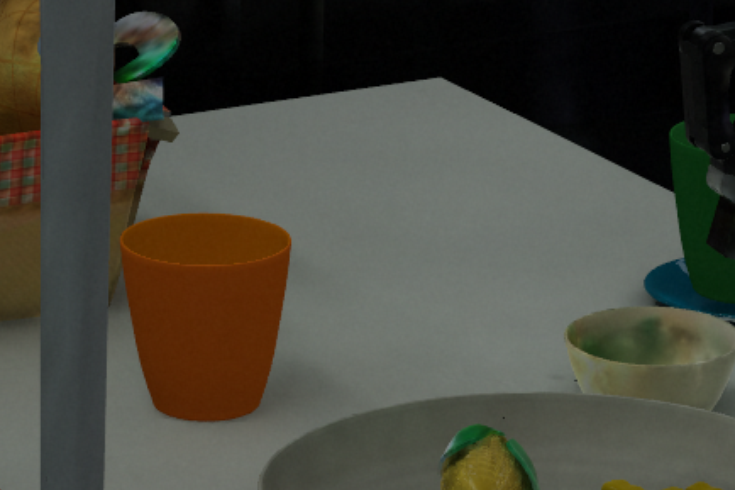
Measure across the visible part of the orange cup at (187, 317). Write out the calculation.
Physical size ≈ 6.8 cm
Endpoints: (130, 317), (281, 317)
Size in pixels = 281 - 130 = 151 px
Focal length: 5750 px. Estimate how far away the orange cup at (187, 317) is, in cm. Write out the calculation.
Depth = focal length * physical size / size in pixels = 5750 * 6.8 / 151 = 258.9 cm
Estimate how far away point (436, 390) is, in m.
2.67
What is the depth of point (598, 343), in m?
2.66
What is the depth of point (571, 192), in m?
2.97
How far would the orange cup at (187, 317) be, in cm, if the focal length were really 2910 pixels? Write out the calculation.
Depth = focal length * physical size / size in pixels = 2910 * 6.8 / 151 = 131.0 cm
